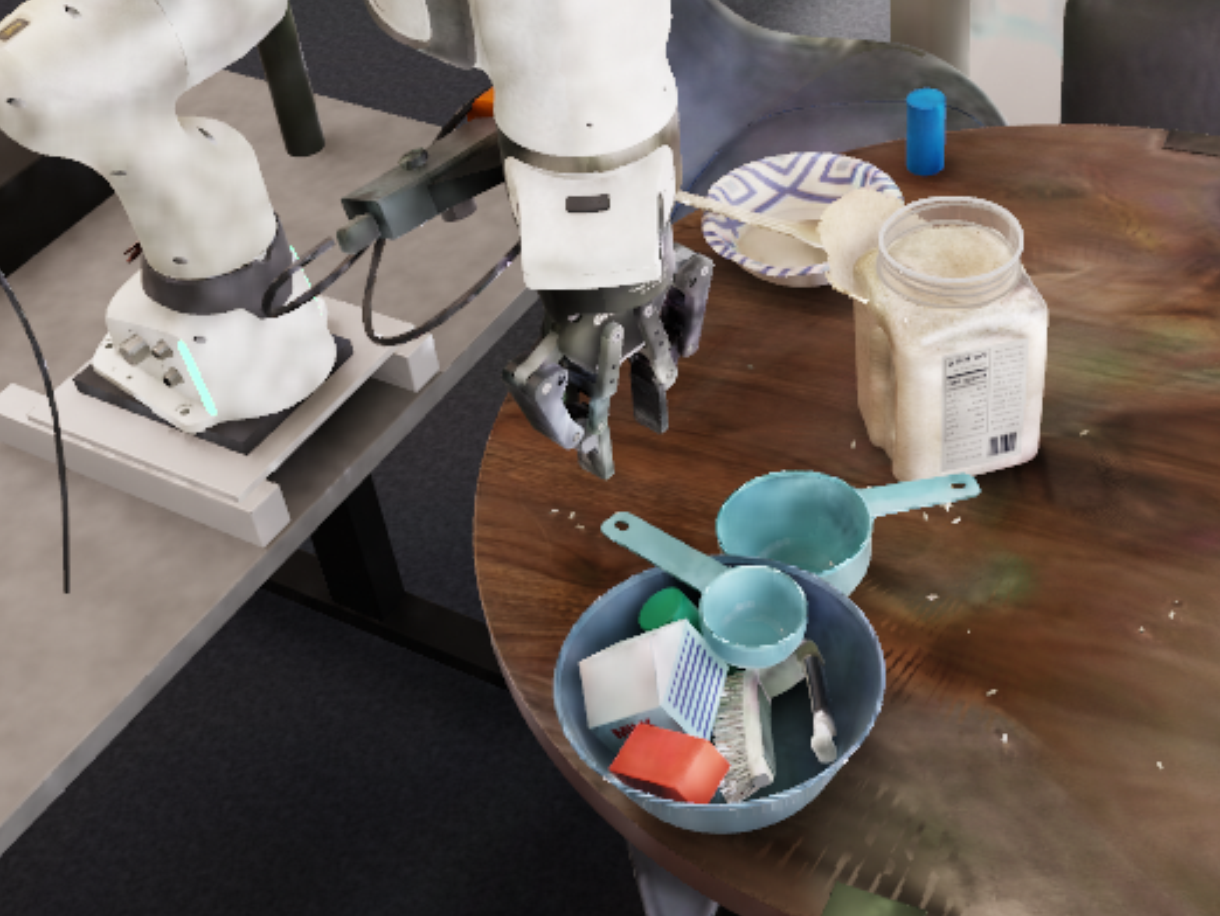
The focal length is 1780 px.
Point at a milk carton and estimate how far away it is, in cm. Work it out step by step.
Pixel: (634, 671)
Edge pixels: (584, 697), (726, 675)
Span in pixels = √((726 - 584)² + (697 - 675)²) = 144 px
True span ≈ 8.1 cm
Distance from the camera = focal length × true span / span in pixels = 1780 × 8.1 / 144 = 100.1 cm
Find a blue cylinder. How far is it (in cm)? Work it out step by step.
Pixel: (926, 113)
Edge pixels: (926, 88), (926, 175)
Span in pixels = 175 - 88 = 87 px
True span ≈ 6.5 cm
Distance from the camera = focal length × true span / span in pixels = 1780 × 6.5 / 87 = 133.0 cm
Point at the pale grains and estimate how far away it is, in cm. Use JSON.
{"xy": [861, 234], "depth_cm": 111.5}
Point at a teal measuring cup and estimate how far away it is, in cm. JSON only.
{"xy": [828, 531], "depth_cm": 108.4}
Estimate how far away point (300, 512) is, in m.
1.533
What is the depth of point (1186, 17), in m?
2.151
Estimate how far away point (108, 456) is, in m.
1.543
